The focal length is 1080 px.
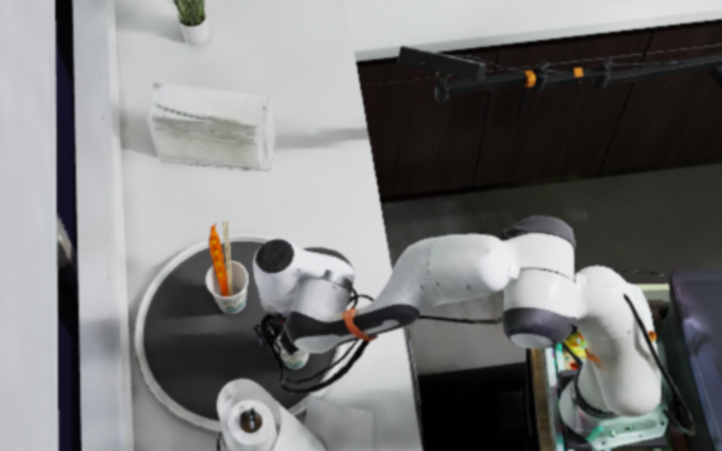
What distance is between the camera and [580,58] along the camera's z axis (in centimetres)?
293.8

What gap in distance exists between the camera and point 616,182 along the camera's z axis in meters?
3.516

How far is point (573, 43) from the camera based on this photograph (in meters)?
2.873

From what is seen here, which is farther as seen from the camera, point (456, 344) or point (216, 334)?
point (456, 344)

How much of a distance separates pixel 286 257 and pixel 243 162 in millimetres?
700

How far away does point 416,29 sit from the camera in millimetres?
2722

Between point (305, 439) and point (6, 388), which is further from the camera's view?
point (305, 439)

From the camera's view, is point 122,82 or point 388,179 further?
point 388,179

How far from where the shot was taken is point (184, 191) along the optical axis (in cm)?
249.4

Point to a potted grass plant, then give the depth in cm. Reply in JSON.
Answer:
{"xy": [196, 31], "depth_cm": 264.0}

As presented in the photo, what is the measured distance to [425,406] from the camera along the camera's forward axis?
10.317ft

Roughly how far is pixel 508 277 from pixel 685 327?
0.656m

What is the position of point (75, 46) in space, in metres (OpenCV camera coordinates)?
(-0.680, -0.427, 2.560)

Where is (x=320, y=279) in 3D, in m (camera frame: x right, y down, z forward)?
(-0.070, 0.094, 1.880)

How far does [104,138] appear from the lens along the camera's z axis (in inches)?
96.03

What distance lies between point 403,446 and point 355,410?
0.410ft

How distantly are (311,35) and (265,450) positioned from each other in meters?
1.179

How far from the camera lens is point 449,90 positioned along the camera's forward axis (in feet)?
7.111
